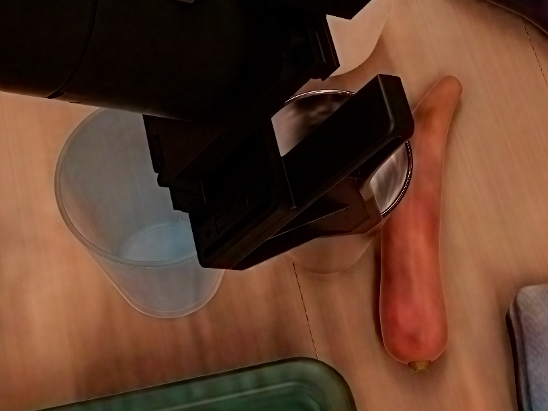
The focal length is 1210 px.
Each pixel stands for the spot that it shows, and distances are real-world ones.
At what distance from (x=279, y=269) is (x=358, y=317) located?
0.044 meters

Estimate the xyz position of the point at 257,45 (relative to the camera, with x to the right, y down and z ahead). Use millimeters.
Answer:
(-5, -51, 382)

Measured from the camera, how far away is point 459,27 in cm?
63.6

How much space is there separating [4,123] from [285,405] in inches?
8.76

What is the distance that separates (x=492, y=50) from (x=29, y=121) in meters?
0.242

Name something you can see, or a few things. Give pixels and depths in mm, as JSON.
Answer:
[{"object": "orange-red vegetable", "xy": [426, 317], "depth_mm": 534}]

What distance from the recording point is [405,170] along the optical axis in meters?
0.515

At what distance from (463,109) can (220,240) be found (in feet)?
0.762

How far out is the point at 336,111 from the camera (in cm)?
38.5

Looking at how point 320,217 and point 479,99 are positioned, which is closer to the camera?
point 320,217

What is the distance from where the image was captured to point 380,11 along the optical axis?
1.864 ft

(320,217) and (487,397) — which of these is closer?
(320,217)

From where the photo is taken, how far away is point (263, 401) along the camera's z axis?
0.478 metres

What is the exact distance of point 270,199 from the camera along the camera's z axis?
1.316ft

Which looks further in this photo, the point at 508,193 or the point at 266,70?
the point at 508,193

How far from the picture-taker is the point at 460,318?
1.853ft

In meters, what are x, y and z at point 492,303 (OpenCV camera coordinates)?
(0.102, 0.046, 0.568)

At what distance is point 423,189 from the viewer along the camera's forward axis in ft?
1.852
